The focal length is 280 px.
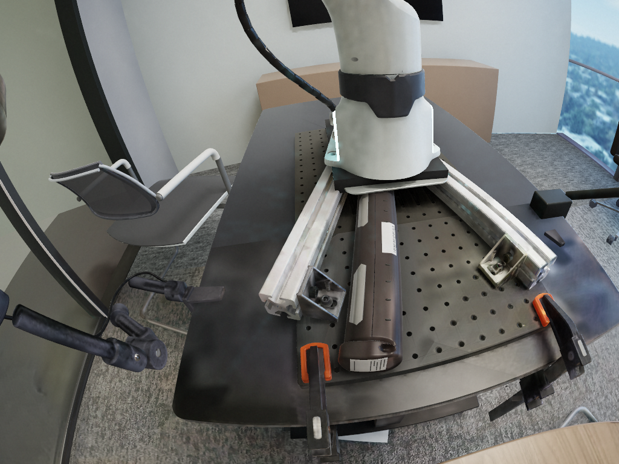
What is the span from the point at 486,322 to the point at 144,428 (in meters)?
1.26

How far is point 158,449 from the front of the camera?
29.26 inches

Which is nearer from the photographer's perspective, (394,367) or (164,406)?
(394,367)

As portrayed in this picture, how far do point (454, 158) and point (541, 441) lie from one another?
522mm

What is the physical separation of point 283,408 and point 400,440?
78.8cm

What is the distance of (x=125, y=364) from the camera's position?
0.19 m

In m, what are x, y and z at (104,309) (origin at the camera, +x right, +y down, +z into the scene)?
(-1.164, 0.438, 1.250)

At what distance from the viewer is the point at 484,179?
450 millimetres

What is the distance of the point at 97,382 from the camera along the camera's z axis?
964 mm

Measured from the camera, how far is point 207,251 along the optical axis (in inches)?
62.31

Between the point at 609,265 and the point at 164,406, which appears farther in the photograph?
the point at 609,265

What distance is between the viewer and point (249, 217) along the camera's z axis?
46.6cm

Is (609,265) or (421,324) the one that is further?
(609,265)

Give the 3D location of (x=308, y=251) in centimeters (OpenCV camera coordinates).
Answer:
(-0.1, 2.1, 31.0)

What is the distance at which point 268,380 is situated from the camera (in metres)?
0.25

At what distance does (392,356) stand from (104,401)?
141.6cm

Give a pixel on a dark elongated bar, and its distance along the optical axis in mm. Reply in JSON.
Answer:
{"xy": [372, 269], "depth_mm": 278}

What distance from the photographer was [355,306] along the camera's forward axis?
256mm
